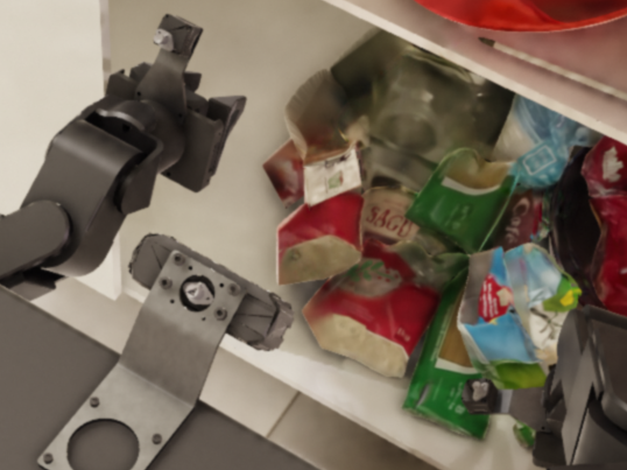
is the red food bag at (x=392, y=323) closer than 3 meters to the camera
Return a boolean. Answer: true
Of the surface at (x=8, y=316) and the green packet at (x=462, y=203), which sits deeper in the scene? Answer: green packet at (x=462, y=203)
how far is the red food bag at (x=392, y=323) from the small white carton at (x=349, y=179) in real life
Answer in m. Just the number. Answer: 0.15
I'd like the distance from the camera to the small white carton at (x=349, y=179). Answer in m. Just the number. Answer: 1.87
